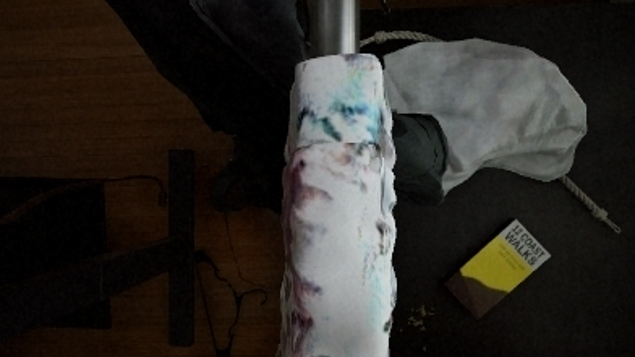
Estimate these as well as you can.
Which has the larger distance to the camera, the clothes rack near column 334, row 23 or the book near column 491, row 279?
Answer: the book
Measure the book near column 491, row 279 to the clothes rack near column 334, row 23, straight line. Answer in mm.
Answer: 535 mm
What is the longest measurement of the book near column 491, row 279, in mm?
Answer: 172 mm
